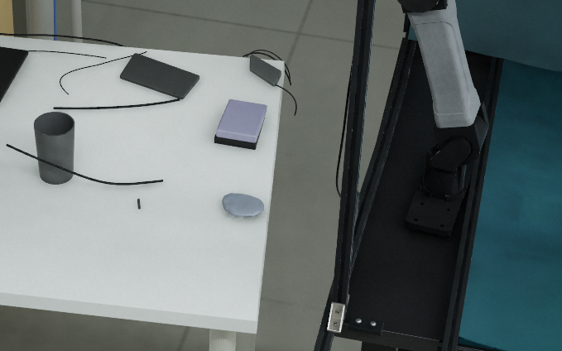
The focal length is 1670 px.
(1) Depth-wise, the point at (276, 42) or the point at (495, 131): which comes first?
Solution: point at (495, 131)
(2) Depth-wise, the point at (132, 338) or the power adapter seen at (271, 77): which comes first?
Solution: power adapter seen at (271, 77)
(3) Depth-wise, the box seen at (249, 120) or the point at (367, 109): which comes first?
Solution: box seen at (249, 120)
